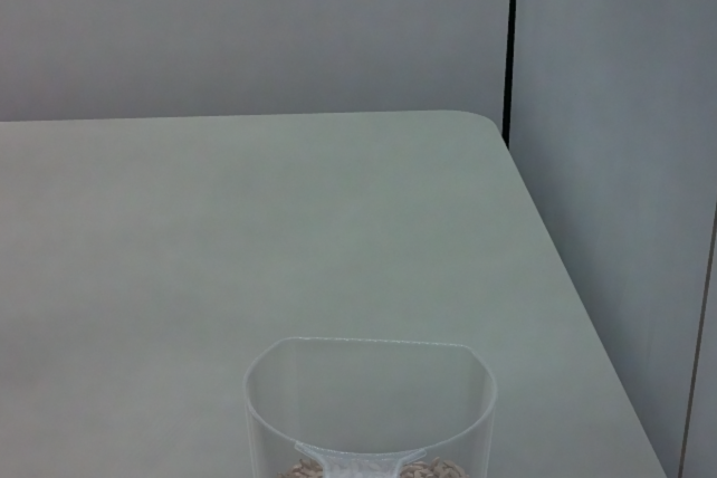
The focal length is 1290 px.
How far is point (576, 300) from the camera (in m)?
0.57
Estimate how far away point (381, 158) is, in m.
0.73
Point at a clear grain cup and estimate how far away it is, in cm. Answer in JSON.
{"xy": [379, 430], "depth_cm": 39.0}
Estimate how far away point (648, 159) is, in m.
0.49
